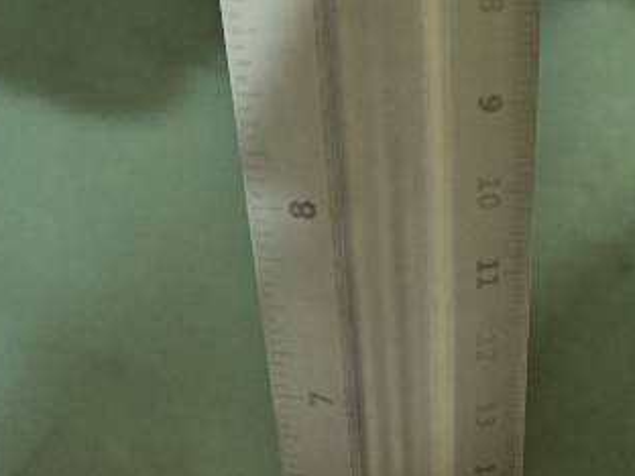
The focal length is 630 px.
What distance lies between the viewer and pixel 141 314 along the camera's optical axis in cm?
13.0

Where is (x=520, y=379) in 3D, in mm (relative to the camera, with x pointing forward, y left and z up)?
(75, -25, -17)

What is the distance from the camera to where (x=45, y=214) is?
0.126m

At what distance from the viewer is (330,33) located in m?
0.061

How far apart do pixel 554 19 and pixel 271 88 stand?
0.181 feet

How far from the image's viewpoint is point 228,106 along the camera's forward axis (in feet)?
0.365

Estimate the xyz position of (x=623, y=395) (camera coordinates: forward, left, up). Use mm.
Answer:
(117, -61, -31)

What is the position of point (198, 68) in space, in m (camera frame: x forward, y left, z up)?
(0.110, 0.019, 0.029)

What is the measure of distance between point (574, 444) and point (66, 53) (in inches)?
4.66

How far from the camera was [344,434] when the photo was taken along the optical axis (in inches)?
3.24

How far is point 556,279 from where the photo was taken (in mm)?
111

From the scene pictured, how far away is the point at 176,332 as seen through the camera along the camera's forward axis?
0.427 ft

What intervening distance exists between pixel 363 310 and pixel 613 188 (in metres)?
0.057

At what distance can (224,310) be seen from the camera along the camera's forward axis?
0.415 ft

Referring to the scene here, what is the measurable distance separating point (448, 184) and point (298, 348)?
2.8cm

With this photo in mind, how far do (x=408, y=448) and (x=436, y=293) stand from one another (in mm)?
22

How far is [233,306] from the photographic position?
126mm

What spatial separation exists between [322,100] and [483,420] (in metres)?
0.044
